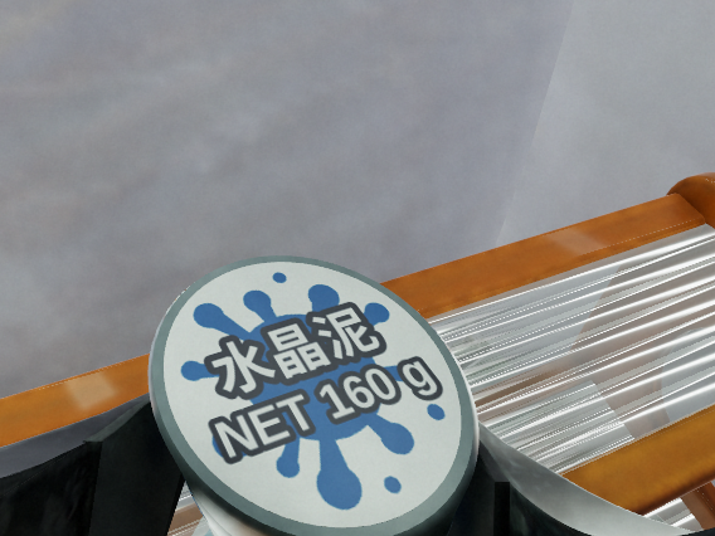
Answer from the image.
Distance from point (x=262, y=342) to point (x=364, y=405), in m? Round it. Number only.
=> 0.02
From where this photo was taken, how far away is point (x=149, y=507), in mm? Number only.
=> 113
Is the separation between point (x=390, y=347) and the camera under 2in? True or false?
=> false
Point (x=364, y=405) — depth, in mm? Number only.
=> 96
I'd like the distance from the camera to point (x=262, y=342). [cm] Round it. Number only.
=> 10
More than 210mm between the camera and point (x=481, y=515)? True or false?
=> false
